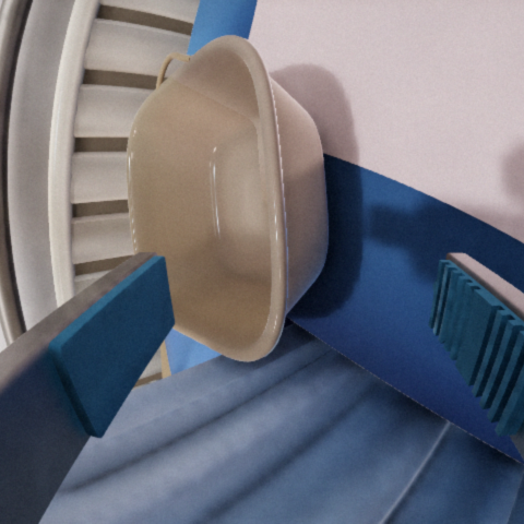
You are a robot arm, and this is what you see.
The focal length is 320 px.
How far left or right should I steer the arm to line up with the beige plastic basin at pixel (x=250, y=190) in cm? Tell me briefly.
Probably 4.4 centimeters left.
How do I reposition the tool tip sideways and up or down so it's aimed at point (x=320, y=330) in cm? Tell me briefly.
Approximately 1.6 centimeters right and 9.7 centimeters down.
left or right to line up w/ point (x=156, y=57)? Tell me briefly.
Left, that's it.
In the direction the fingers point, how far is the beige plastic basin at pixel (x=250, y=190) ahead of the jaws in cm? Tell me briefly.
20.4 centimeters in the pointing direction.
